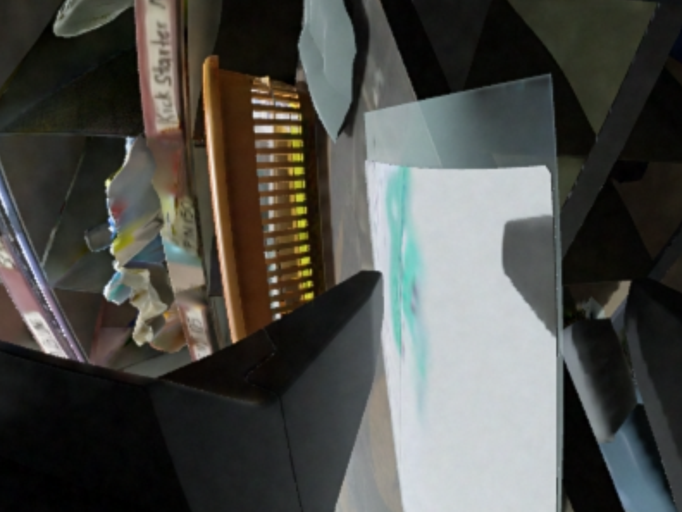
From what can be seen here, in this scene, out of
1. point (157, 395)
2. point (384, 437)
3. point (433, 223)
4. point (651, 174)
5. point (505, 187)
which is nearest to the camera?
point (157, 395)

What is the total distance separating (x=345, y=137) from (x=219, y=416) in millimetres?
211

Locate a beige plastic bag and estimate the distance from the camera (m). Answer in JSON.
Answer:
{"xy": [148, 321], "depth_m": 0.588}

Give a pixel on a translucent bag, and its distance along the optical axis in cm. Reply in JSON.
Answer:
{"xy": [104, 0], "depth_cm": 38.1}

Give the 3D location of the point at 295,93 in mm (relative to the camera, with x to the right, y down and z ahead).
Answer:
(-27, -90, 306)

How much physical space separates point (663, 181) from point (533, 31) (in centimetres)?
30.7

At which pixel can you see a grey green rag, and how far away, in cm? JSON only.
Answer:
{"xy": [334, 64], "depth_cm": 20.6}

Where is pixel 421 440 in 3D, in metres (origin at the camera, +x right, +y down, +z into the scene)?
(0.027, 0.067, 0.193)

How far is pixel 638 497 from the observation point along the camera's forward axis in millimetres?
679

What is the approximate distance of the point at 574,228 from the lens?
620 millimetres

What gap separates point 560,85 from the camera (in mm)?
620

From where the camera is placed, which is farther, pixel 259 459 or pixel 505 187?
pixel 505 187

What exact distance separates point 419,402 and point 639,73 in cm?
42.2

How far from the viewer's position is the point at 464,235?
0.130 metres

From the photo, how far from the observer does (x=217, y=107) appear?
27.0cm

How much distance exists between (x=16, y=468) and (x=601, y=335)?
2.545 ft

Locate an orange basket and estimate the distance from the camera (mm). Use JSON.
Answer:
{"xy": [228, 97], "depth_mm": 284}

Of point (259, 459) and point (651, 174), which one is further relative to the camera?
point (651, 174)

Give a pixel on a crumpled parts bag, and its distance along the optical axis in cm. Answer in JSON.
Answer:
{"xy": [138, 231], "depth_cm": 51.9}

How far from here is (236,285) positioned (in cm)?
30.6

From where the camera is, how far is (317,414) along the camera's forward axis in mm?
74

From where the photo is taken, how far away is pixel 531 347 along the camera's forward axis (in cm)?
10.7
